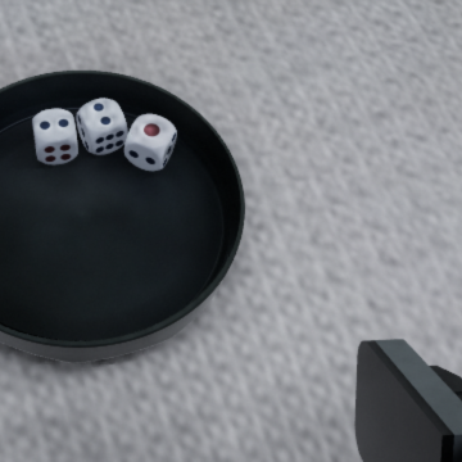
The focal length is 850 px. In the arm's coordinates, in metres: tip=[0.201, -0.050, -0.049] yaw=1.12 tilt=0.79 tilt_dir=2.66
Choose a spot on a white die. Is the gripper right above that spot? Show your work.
White die: at (146, 132)
Where the gripper would land: (111, 459)
Error right in the image ≈ 0.013 m
Error up in the image ≈ 0.079 m
Image right, in the arm's axes = (cos(yaw), sin(yaw)) = (cos(1.12), sin(1.12)) = (0.436, 0.900)
Image up, in the arm's axes = (-sin(yaw), cos(yaw)) = (-0.900, 0.436)
Move = error right * image right + error up * image up = 0.013 * (0.436, 0.900) + 0.079 * (-0.900, 0.436) = (-0.065, 0.046) m
Target = tip + move = (0.201, -0.050) + (-0.065, 0.046) = (0.136, -0.004) m
Length of the move = sqrt((-0.065)^2 + 0.046^2) = 0.080 m
Lined up (within 0.02 m)? 0.080 >= 0.02, so no
